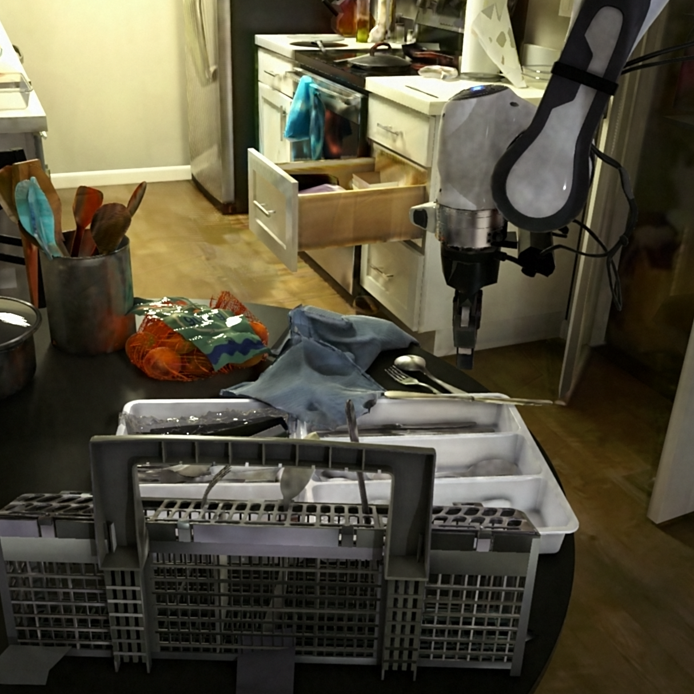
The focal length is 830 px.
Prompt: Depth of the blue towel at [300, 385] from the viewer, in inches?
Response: around 42.5 in

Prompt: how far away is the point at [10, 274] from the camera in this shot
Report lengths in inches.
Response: around 88.5 in

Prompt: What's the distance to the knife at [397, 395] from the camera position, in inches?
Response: around 43.0 in

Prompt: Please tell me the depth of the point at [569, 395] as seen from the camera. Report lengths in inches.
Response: around 107.3 in

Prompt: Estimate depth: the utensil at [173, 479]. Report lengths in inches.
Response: around 37.0 in

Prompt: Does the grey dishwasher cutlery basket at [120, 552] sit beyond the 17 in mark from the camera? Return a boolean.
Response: true

